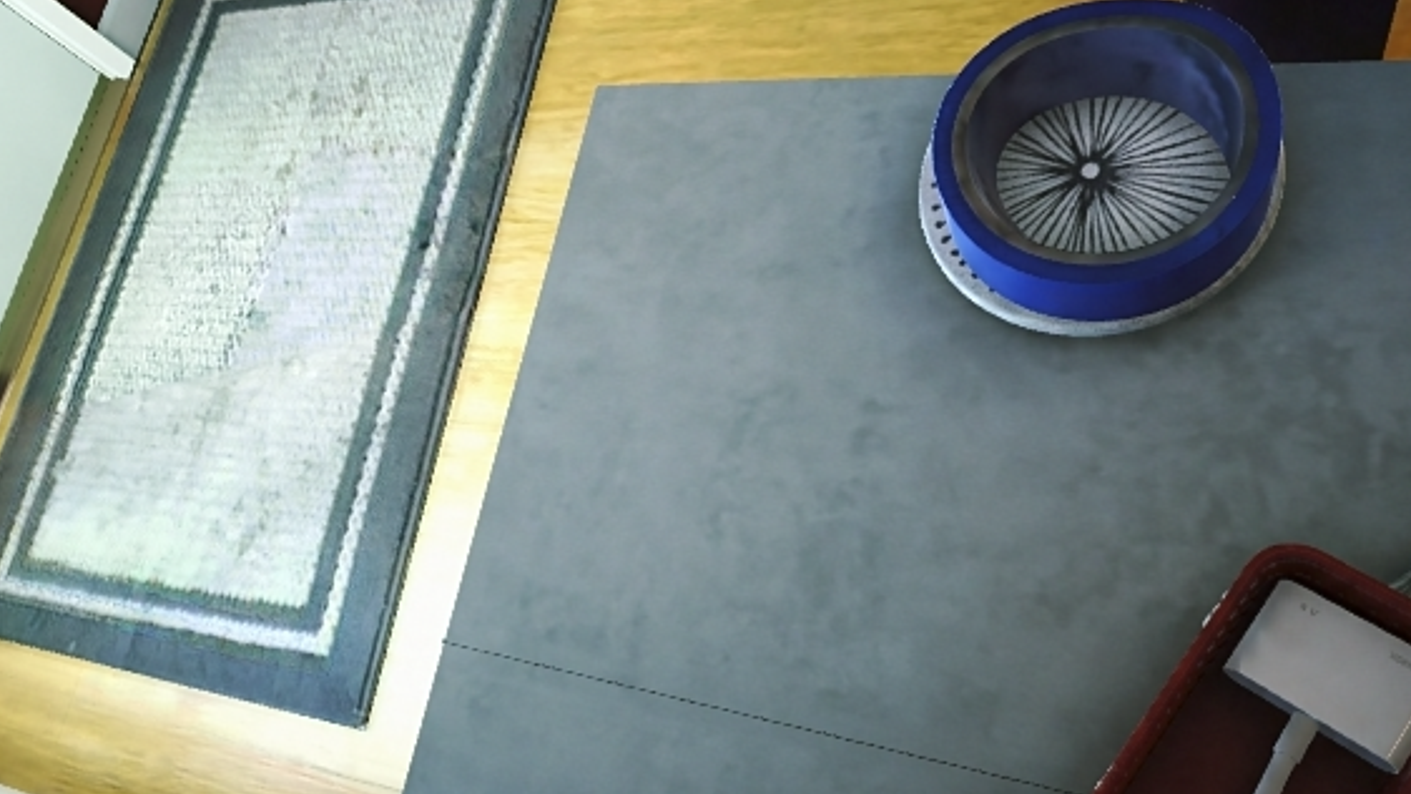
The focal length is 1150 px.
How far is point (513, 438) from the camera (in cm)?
41.4
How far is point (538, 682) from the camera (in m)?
0.375
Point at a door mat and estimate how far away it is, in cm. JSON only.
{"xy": [382, 96], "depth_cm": 162.0}
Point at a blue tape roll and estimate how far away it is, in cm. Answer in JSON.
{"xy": [1168, 59], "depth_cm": 34.1}
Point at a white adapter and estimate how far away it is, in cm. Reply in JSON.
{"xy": [1379, 707], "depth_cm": 25.0}
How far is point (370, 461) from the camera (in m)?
1.392
